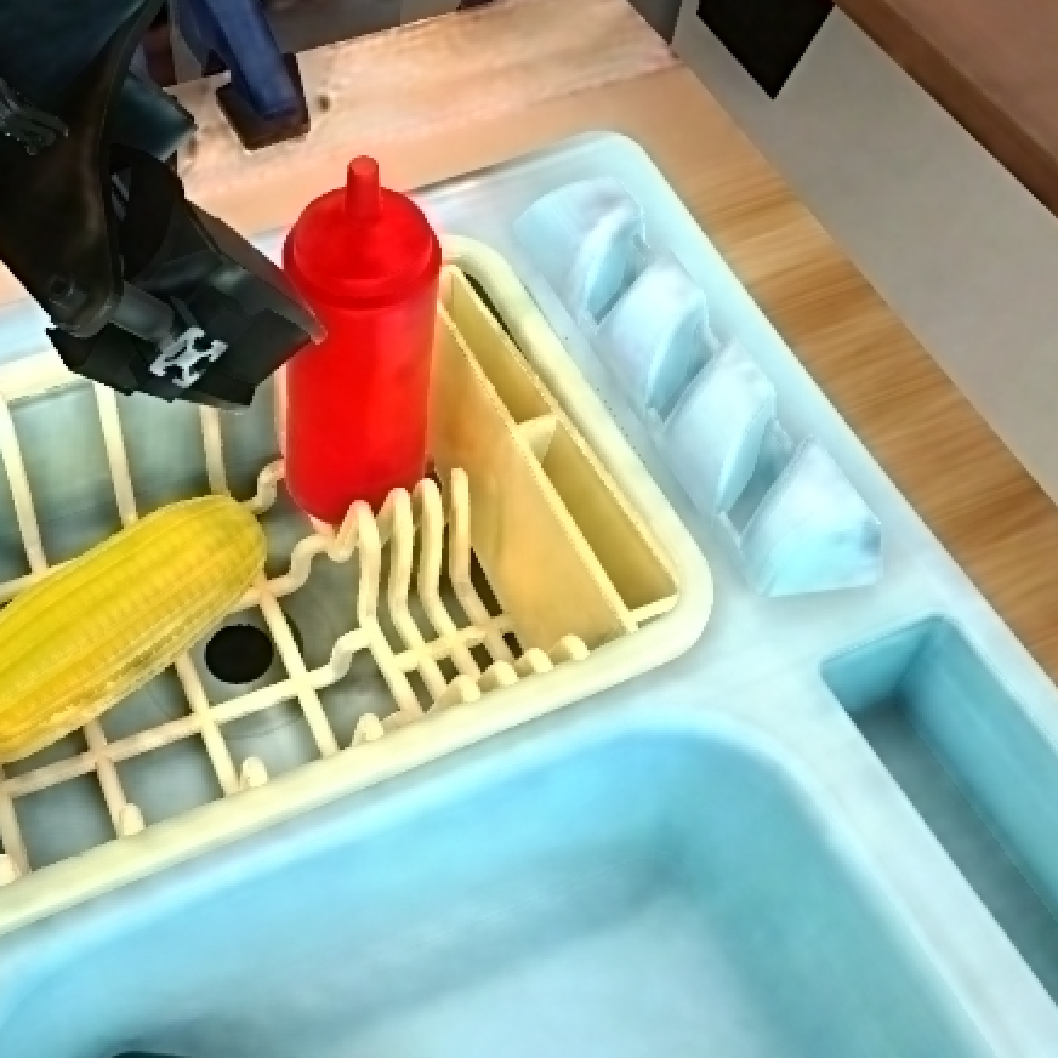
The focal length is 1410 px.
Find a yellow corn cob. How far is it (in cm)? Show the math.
Pixel: (15, 695)
Edges: (65, 564), (145, 684)
Apparent size = sqrt((145 - 65)^2 + (684 - 564)^2) = 144 px
Physical size ≈ 3.4 cm
Distance = focal length * physical size / apparent size = 1410 * 3.4 / 144 = 33.3 cm
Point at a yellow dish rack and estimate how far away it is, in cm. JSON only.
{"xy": [581, 619], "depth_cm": 31.4}
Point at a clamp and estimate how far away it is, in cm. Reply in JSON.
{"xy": [214, 8], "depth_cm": 50.9}
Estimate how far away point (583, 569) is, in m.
0.31
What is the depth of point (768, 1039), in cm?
30.3
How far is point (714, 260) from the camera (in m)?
0.37
